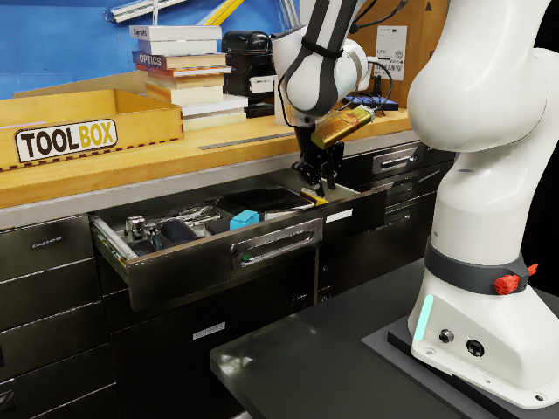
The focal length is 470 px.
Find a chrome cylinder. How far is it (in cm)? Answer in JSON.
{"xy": [135, 234], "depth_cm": 91.5}
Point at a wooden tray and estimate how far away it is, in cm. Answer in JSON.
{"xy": [139, 120], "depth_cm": 99.7}
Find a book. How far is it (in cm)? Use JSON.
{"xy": [174, 58], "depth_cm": 111.3}
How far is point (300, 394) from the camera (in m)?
0.602
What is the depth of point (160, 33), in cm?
110.1
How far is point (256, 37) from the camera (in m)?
1.226
